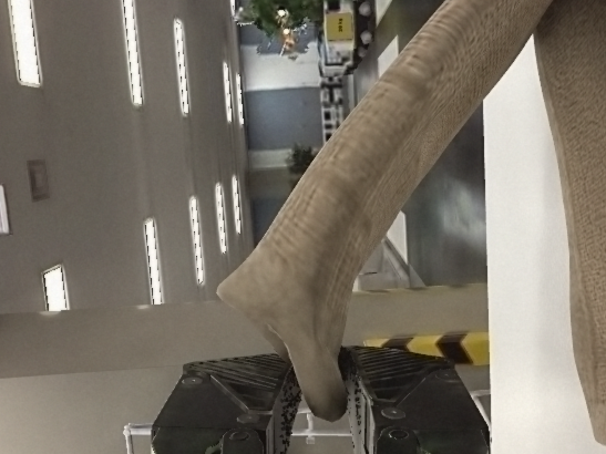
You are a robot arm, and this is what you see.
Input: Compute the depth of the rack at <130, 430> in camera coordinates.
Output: 75.8 inches.
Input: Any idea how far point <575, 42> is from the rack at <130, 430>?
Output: 74.9 inches.
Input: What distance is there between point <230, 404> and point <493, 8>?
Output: 4.7 inches.
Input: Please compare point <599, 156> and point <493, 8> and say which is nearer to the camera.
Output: Point <493, 8>.
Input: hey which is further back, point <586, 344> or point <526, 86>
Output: Point <526, 86>.
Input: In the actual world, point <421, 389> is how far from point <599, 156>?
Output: 6.8 inches.
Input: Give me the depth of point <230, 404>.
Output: 5.6 inches.
